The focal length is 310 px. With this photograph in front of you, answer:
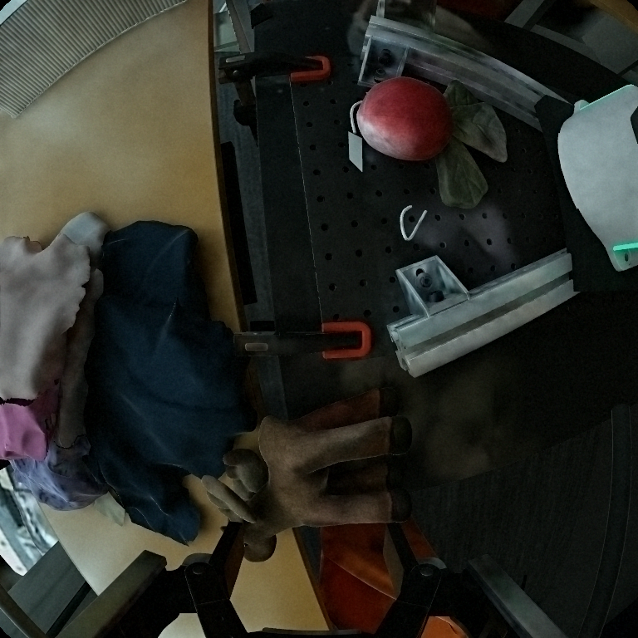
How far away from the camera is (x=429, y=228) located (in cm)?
24.7

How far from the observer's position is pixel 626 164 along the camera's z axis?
125 millimetres

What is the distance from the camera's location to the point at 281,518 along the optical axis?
21.9 centimetres

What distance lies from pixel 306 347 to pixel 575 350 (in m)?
0.32

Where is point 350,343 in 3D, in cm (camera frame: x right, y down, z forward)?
(2.4, 1.9, 23.6)

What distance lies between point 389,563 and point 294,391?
174 millimetres

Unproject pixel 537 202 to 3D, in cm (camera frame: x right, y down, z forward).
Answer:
(22.8, -12.2, 24.7)

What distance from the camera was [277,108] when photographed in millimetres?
247

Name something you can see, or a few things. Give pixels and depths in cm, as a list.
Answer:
- dark blue clothing [142,447]: 25.3 cm
- brown plush toy [331,496]: 22.5 cm

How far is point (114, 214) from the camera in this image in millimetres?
266

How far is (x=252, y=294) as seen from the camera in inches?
11.92

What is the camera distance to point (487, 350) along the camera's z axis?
26.8cm

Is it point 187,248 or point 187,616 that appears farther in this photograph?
point 187,616

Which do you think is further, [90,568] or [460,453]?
[90,568]

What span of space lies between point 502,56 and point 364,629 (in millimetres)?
989

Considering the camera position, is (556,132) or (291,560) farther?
(291,560)

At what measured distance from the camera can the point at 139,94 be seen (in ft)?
0.84

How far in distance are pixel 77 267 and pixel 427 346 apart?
0.30 meters
